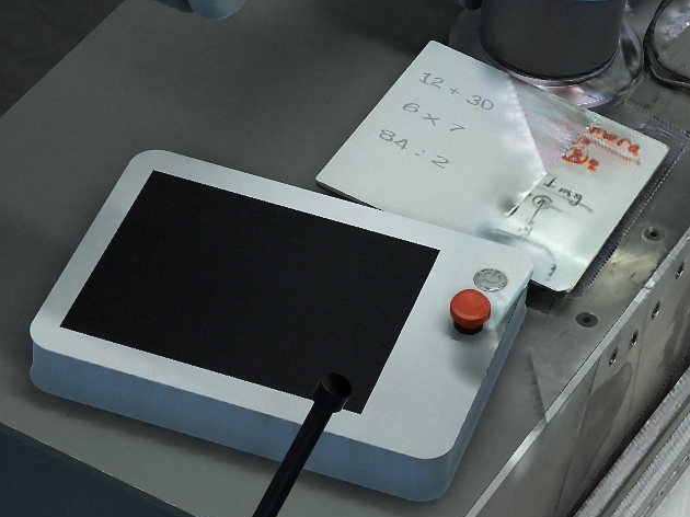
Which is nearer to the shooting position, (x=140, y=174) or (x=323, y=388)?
(x=323, y=388)

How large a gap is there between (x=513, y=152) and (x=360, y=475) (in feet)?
1.176

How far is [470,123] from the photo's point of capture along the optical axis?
8.465 ft

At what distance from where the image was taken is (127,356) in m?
2.342

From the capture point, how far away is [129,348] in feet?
7.704

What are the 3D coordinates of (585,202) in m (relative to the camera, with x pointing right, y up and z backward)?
(0.186, 0.044, -2.533)

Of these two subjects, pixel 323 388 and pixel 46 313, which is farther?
pixel 46 313

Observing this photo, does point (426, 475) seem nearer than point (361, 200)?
Yes

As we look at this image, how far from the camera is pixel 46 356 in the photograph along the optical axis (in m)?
2.351

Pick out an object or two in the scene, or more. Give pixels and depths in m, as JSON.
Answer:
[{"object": "control box", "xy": [251, 259], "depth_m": 2.425}]

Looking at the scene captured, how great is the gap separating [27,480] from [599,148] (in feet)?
1.721

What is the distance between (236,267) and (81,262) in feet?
0.373

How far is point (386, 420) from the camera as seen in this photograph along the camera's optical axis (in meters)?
2.313

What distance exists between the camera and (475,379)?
2.348 m

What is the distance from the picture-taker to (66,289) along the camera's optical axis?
2.388 m

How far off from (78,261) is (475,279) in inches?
11.56

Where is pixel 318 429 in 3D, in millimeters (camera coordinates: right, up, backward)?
(-17, -111, -2116)

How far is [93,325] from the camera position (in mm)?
2362
